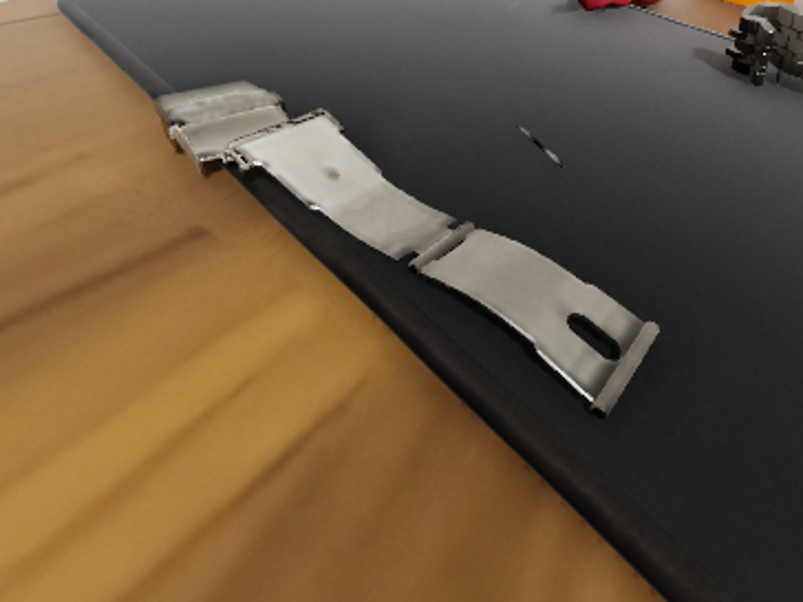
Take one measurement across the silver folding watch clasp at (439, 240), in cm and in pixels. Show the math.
Real span ≈ 7.8 cm
Opposite edges: (271, 125), (632, 374)
Apparent span = √((632 - 271)² + (374 - 125)²) = 439 px
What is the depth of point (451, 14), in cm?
19.6
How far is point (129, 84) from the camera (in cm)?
13.0
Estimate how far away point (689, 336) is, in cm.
7.8
